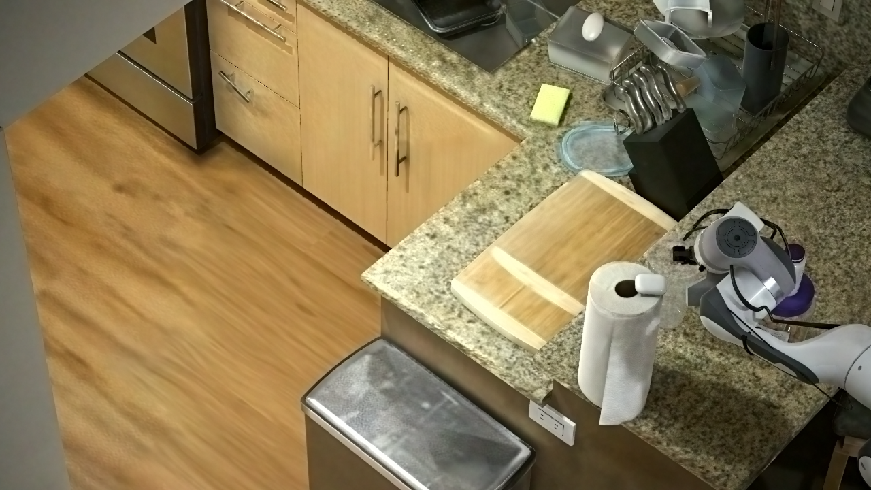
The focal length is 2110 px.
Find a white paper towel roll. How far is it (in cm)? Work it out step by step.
Position in the image: (608, 339)
Edges: (608, 425), (630, 262)
Span in the image = sqrt((630 - 608)**2 + (425 - 262)**2) = 164 px
Physical span ~ 33.0 cm
Distance from the camera = focal length * physical span / span in the image = 2110 * 33.0 / 164 = 424.6 cm
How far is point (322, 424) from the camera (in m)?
4.474
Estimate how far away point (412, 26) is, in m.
4.974
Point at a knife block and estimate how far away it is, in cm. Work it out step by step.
Position in the image: (684, 156)
Edges: (629, 156), (700, 125)
Span in the image = sqrt((700 - 629)**2 + (156 - 125)**2) = 77 px
Physical span ~ 16.7 cm
Distance from the camera = focal length * physical span / span in the image = 2110 * 16.7 / 77 = 457.6 cm
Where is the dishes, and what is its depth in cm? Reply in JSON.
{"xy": [660, 36], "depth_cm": 478.9}
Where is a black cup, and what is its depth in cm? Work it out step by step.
Position in the image: (756, 62)
Edges: (743, 54), (785, 59)
Span in the image = sqrt((785 - 743)**2 + (59 - 54)**2) = 42 px
Physical span ~ 9.3 cm
Distance from the camera = focal length * physical span / span in the image = 2110 * 9.3 / 42 = 467.2 cm
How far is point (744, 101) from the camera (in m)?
4.782
